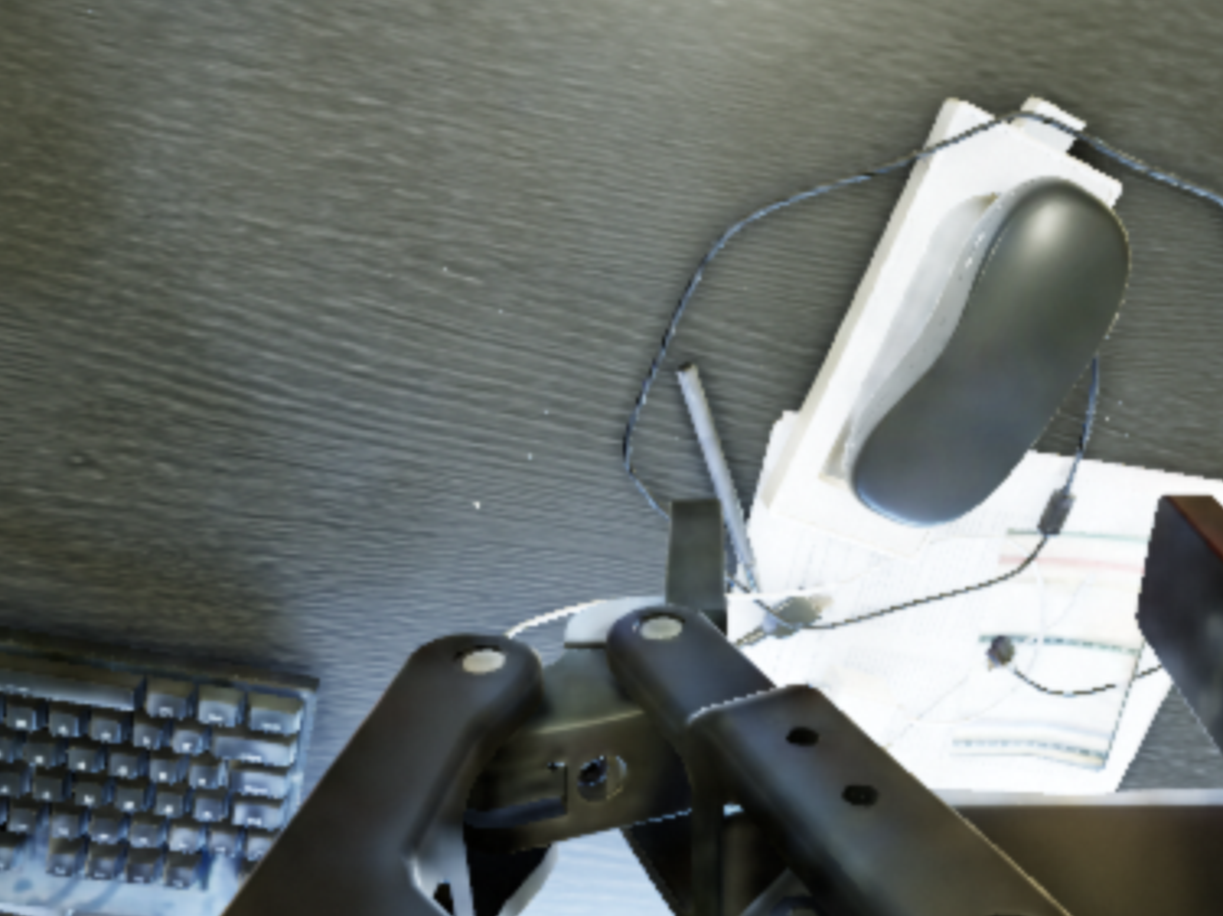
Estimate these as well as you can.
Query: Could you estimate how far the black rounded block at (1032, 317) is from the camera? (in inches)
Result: About 19.8 in.
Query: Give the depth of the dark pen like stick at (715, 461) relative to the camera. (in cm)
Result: Roughly 56.7 cm from the viewpoint.
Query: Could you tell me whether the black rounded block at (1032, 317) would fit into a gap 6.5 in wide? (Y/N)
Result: Y.
